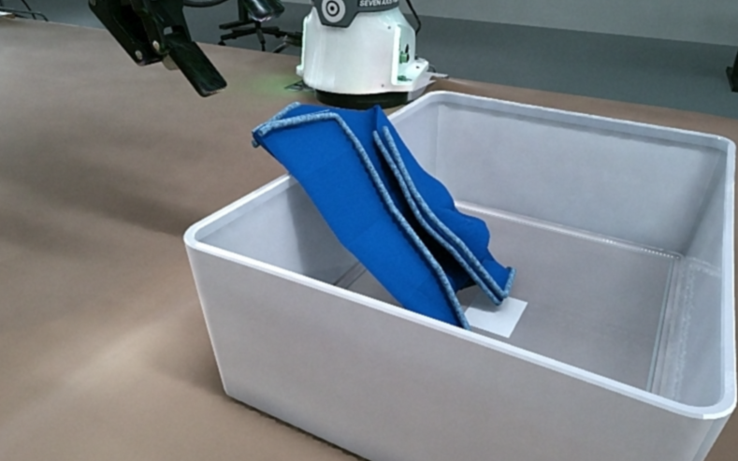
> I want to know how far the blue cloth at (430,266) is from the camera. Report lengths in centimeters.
38.1 centimetres
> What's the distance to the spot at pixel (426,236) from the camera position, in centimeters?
40.7 centimetres
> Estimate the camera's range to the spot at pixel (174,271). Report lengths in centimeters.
45.5 centimetres
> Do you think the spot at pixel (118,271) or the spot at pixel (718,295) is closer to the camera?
the spot at pixel (718,295)
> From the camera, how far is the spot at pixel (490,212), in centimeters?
54.6 centimetres
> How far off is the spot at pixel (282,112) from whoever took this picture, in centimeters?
38.4 centimetres
